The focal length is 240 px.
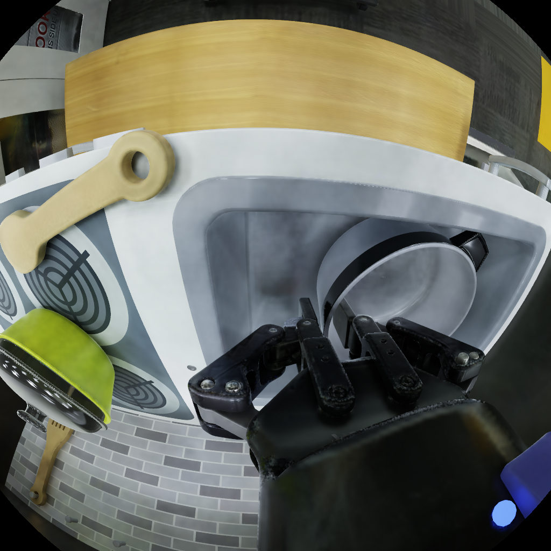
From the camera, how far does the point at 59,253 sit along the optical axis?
0.336 feet

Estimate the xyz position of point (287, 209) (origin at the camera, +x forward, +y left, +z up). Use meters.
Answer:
(0.093, -0.005, 0.026)

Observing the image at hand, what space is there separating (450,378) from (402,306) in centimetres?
14.8

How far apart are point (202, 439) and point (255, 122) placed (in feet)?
1.985

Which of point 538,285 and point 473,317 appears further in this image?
point 473,317

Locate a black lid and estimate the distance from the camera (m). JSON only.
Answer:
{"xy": [50, 395], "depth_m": 0.087}

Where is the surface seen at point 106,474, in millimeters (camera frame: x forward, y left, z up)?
(157, 193, -228)

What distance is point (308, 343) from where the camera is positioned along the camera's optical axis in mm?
98

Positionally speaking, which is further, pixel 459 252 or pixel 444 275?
pixel 444 275

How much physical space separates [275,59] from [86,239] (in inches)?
22.19

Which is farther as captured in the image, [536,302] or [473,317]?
[473,317]

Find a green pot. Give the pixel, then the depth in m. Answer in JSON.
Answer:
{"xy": [76, 355], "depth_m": 0.118}

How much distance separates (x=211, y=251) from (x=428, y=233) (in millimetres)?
124

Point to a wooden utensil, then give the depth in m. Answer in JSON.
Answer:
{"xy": [75, 199], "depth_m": 0.076}

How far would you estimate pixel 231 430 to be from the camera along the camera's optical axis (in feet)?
0.244

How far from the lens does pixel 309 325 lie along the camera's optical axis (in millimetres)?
121

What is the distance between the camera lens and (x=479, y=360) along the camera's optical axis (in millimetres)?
75

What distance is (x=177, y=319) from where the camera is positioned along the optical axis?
0.429ft

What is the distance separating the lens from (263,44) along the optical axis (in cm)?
36.7

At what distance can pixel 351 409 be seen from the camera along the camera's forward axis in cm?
6.5
